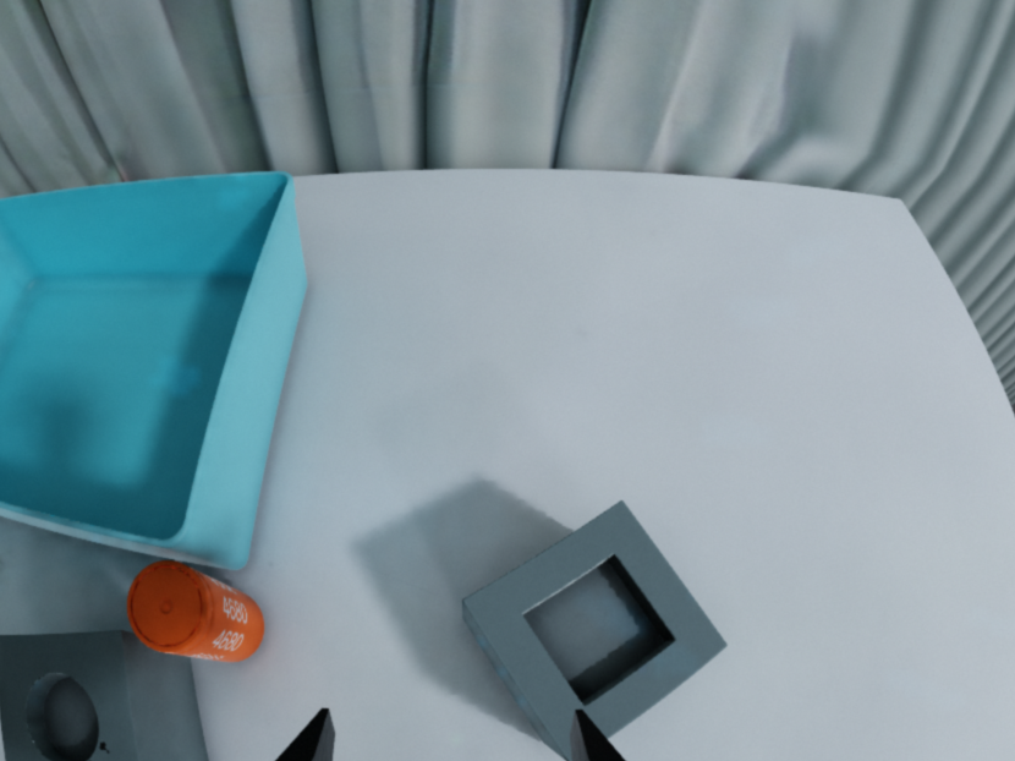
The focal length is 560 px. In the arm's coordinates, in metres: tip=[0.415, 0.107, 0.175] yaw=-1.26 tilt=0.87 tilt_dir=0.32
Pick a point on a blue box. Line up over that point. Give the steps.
Blue box: pixel (152, 363)
Going straight down, the gripper lands at: (457, 696)
Error right in the picture ≈ -0.238 m
Error up in the picture ≈ 0.216 m
Picture right, in the arm's axes = (cos(yaw), sin(yaw)) = (cos(-1.26), sin(-1.26)) = (0.306, -0.952)
Picture up, in the arm's axes = (-sin(yaw), cos(yaw)) = (0.952, 0.306)
Move = error right · picture right + error up · picture up = -0.238 · (0.306, -0.952) + 0.216 · (0.952, 0.306) = (0.133, 0.293) m
Goal = tip + move = (0.415, 0.107) + (0.133, 0.293) = (0.548, 0.400) m
Length of the move = √(0.133² + 0.293²) = 0.322 m
Lined up already (within 0.02 m)? 0.322 ≥ 0.02, so no
